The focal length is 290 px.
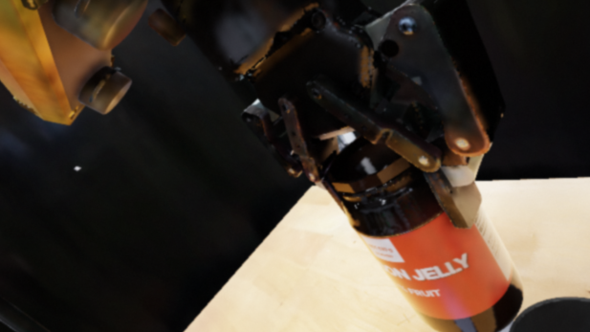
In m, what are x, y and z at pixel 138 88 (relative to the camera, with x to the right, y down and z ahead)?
(-0.354, -0.175, 0.660)

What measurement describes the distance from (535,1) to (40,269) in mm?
945

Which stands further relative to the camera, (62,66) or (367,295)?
(367,295)

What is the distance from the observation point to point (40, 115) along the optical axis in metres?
0.126

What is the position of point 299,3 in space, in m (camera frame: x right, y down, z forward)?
(0.002, -0.059, 0.105)

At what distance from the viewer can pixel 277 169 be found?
0.833 m

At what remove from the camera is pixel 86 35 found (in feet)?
0.221

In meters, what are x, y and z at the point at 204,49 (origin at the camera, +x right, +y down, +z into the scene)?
(-0.040, -0.051, 0.128)

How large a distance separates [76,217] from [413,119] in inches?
26.68

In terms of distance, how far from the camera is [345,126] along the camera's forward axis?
14.4 cm

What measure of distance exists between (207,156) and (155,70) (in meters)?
0.232

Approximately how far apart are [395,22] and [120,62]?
71.7cm

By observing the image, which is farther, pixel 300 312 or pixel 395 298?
pixel 300 312

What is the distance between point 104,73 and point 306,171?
0.122 metres

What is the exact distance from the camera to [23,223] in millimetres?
544

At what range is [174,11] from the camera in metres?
0.121

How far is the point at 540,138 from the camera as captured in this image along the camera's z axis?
57.6 cm

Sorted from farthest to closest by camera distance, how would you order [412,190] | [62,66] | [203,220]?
[203,220], [412,190], [62,66]

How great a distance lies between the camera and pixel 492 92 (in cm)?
10.7

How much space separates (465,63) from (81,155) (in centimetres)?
69.8

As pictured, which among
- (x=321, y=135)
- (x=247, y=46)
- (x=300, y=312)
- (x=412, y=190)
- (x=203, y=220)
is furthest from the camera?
(x=203, y=220)

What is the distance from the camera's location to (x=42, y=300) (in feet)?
1.789

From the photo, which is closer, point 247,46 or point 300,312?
point 247,46
